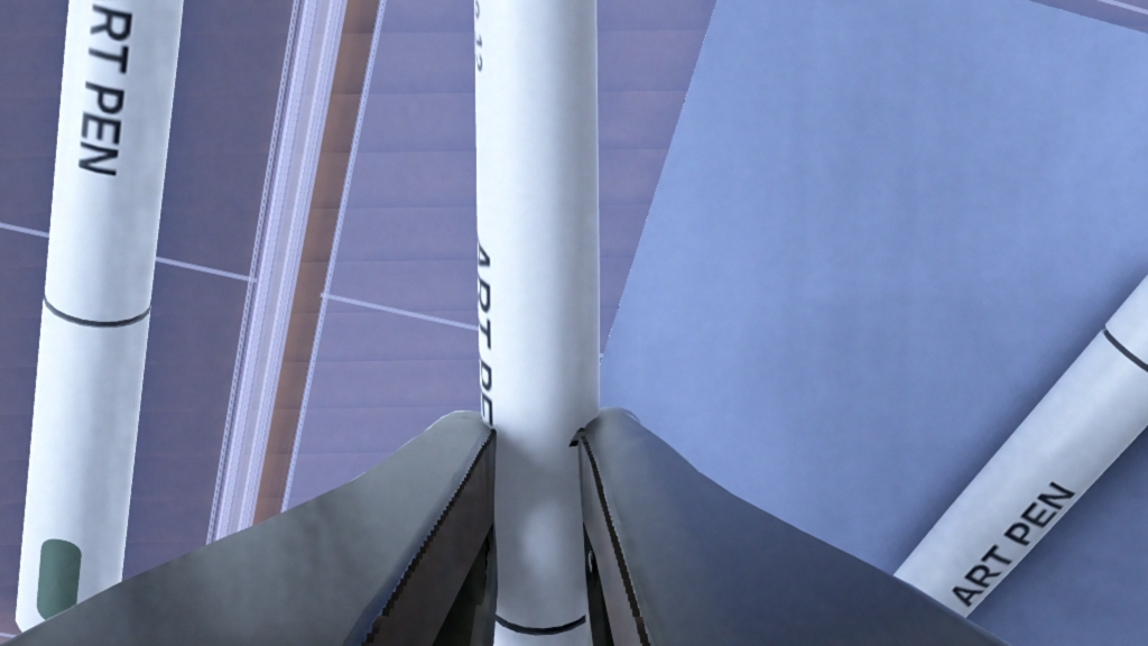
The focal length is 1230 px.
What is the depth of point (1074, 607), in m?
0.183
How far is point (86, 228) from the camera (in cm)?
13.6
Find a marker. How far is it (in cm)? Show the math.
Pixel: (118, 81)
Edges: (56, 155), (165, 165)
Apparent size = √((165 − 56)² + (165 − 155)²) = 109 px
True size ≈ 1.1 cm
Distance from the camera = focal length × true size / apparent size = 1230 × 1.1 / 109 = 12.4 cm
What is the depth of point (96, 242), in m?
0.137
